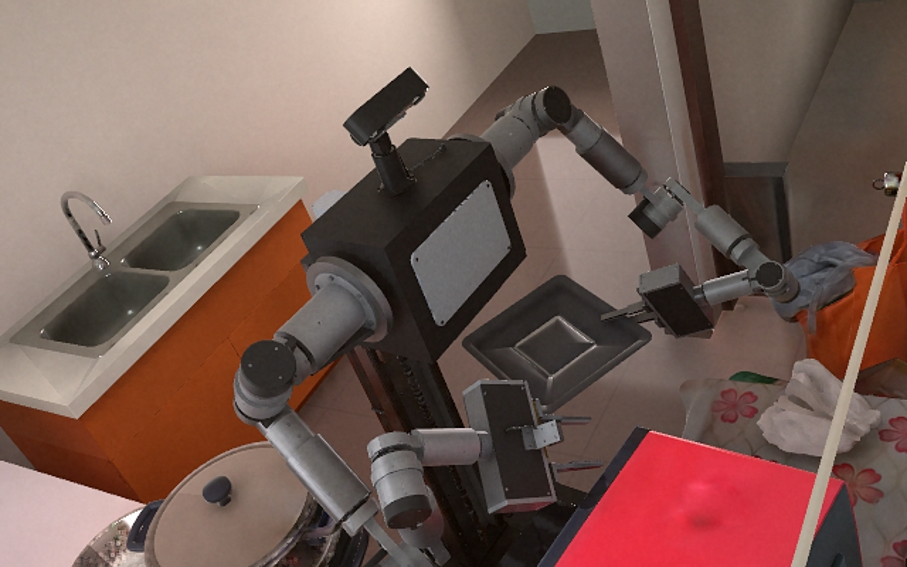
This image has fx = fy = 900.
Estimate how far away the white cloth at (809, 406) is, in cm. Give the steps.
Actual span: about 16.9 cm
Edges: (782, 450), (831, 373)
Span in the image = sqrt((831 - 782)^2 + (450 - 373)^2) = 91 px
Depth = focal length * actual span / span in the image = 900 * 16.9 / 91 = 167.1 cm
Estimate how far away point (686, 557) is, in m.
1.10
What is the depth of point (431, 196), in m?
1.37
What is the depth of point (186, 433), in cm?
277.0
